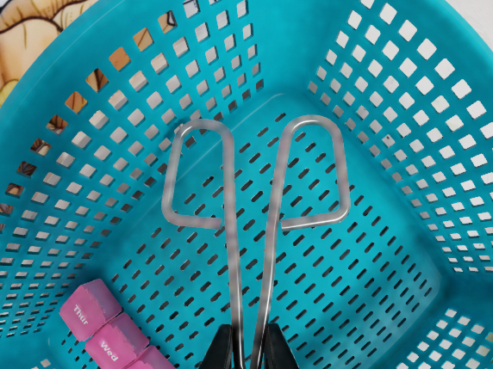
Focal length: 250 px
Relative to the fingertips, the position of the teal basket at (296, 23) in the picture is higher.
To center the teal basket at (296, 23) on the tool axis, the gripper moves 2.4 cm right and 12.8 cm up.
